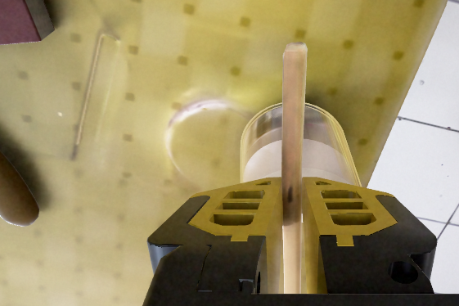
How far is the brown handle located at (3, 182) from the end effector fingertips? Report lengths in mm.
146
